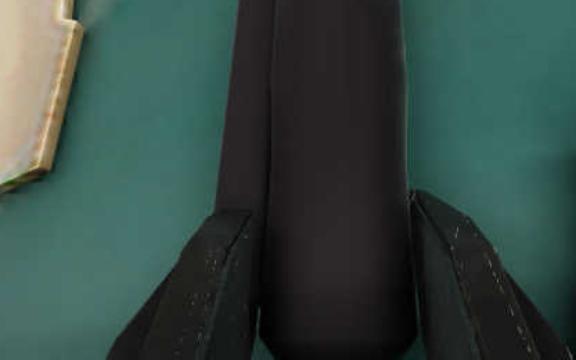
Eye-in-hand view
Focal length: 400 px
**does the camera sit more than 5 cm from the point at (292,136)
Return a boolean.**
true

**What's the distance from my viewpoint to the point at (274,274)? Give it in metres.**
about 0.074 m

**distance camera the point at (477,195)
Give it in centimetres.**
about 10.4 cm

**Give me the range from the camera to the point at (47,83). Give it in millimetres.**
about 139 mm

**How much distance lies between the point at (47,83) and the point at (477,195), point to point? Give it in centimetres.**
about 13.9 cm

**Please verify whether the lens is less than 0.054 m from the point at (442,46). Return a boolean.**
false

